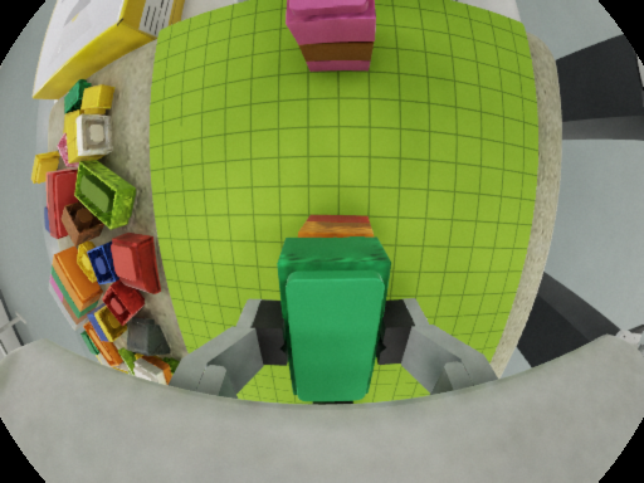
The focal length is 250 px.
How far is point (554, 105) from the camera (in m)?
0.104
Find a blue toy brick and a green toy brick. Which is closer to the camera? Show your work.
Blue toy brick: at (98, 259), depth ≈ 15.3 cm
Green toy brick: at (344, 289), depth ≈ 6.6 cm
Comparison: 6.6 < 15.3
Closer: green toy brick
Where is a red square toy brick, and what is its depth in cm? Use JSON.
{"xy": [118, 303], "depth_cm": 16.2}
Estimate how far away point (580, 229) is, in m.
0.791
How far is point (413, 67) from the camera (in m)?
0.108
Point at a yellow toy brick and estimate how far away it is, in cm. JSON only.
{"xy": [47, 164], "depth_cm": 13.9}
